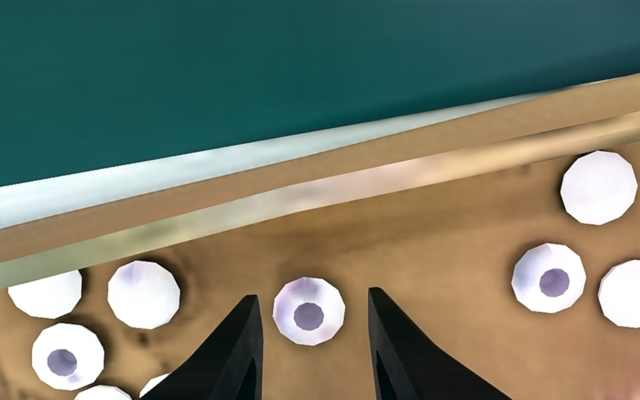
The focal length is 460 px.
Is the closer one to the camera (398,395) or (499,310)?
(398,395)

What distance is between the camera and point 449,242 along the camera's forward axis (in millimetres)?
125

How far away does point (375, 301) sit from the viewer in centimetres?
10.1

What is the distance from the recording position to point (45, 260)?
0.078 m

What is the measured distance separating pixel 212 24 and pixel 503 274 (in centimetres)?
10.4

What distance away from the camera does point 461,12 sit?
0.125 m

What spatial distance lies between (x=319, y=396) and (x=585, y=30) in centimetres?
12.6

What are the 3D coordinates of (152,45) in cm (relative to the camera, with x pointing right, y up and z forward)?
(-4.6, 4.2, 12.6)

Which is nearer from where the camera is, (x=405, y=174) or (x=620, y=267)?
(x=405, y=174)

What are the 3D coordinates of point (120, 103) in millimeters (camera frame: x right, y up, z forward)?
(-56, 27, 128)

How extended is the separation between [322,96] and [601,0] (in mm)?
79

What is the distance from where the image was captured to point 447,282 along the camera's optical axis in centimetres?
12.7

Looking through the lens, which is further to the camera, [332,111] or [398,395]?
[332,111]

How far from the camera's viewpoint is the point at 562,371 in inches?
5.17

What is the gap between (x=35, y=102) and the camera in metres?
0.128

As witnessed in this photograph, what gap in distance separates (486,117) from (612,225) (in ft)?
0.157

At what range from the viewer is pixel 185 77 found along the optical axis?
0.418 ft
